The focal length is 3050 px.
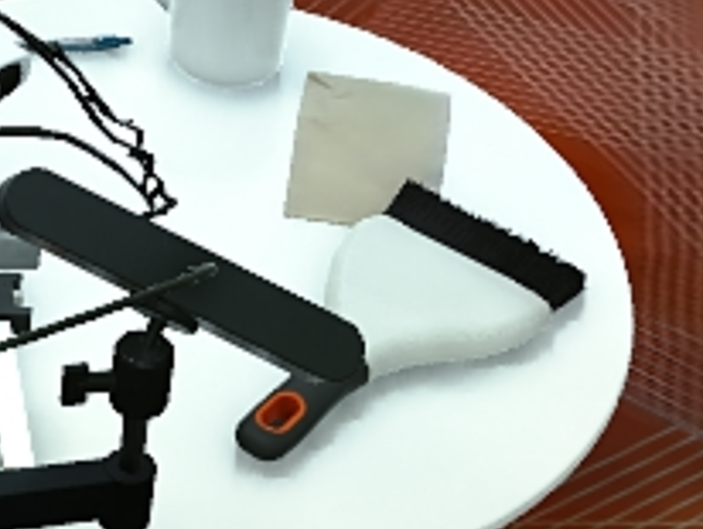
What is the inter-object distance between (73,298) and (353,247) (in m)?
0.187

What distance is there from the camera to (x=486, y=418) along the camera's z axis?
1936mm

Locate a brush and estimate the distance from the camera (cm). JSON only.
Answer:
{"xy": [445, 305], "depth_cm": 197.1}

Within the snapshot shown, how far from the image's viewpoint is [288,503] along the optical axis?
6.075ft

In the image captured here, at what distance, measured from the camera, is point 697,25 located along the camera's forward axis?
2.831 metres

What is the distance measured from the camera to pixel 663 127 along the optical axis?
8.836 ft

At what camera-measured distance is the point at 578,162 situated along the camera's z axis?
2.632 metres

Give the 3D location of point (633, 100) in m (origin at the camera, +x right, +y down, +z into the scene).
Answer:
(0.250, -0.146, 2.718)

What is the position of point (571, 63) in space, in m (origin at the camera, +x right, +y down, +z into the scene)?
(0.198, -0.181, 2.747)

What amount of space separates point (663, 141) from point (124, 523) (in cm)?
137.6

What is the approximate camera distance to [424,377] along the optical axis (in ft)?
6.424

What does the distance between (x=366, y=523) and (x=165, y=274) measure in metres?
0.567

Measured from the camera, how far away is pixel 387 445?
1904mm

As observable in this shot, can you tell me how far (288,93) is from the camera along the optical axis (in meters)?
2.173
